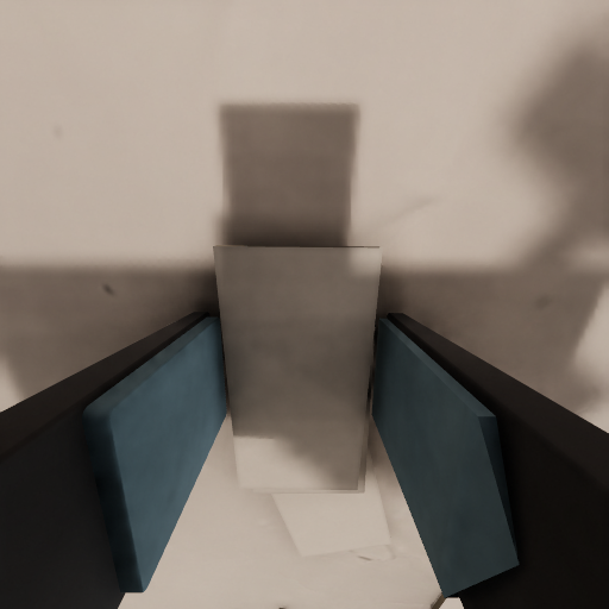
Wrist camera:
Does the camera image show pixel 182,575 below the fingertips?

yes

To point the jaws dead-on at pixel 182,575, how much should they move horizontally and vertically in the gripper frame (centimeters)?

left 5.2 centimetres, then down 10.9 centimetres

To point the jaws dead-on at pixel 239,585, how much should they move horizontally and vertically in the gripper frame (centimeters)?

left 2.7 centimetres, then down 11.7 centimetres

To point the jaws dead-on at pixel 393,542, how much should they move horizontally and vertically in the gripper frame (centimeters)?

right 3.7 centimetres, then down 8.5 centimetres

